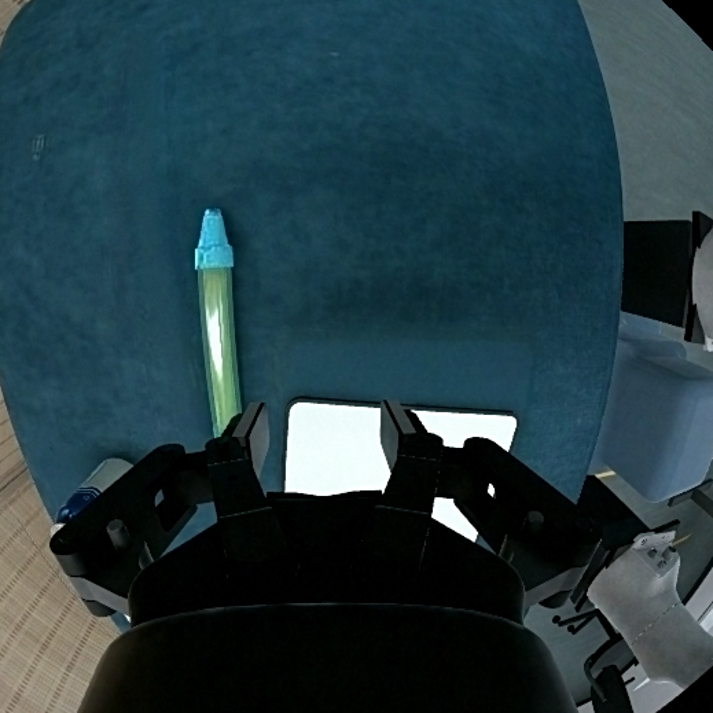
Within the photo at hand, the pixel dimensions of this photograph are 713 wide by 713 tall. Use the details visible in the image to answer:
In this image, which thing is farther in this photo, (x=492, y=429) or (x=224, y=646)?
(x=492, y=429)

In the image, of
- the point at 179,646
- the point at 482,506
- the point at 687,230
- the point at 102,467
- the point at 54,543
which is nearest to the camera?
the point at 179,646

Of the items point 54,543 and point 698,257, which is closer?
point 54,543

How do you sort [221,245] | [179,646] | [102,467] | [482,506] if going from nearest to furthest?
[179,646] < [482,506] < [221,245] < [102,467]

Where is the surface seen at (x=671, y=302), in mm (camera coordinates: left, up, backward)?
(-424, 82, -338)

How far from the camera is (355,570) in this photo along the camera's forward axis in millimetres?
59

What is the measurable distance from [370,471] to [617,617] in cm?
51.6

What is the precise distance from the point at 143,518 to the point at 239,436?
46 mm

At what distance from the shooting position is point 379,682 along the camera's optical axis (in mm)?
19

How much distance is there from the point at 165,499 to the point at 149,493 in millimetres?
22

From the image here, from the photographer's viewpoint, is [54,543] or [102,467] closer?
[54,543]

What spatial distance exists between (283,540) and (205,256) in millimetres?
225

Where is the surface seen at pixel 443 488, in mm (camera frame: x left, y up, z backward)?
(-30, -44, -111)

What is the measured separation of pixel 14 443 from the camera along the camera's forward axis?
1.615ft

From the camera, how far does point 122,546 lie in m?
0.06

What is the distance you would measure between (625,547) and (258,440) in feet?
2.02

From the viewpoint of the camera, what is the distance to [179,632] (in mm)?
23

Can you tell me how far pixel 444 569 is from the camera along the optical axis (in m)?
0.06

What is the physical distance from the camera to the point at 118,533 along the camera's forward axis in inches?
2.45

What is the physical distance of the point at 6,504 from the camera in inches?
18.23

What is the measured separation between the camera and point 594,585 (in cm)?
41.2

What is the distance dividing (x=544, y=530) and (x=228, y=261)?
24.8 centimetres

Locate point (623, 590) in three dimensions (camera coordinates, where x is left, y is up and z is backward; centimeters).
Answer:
(-44.1, -35.4, -36.0)
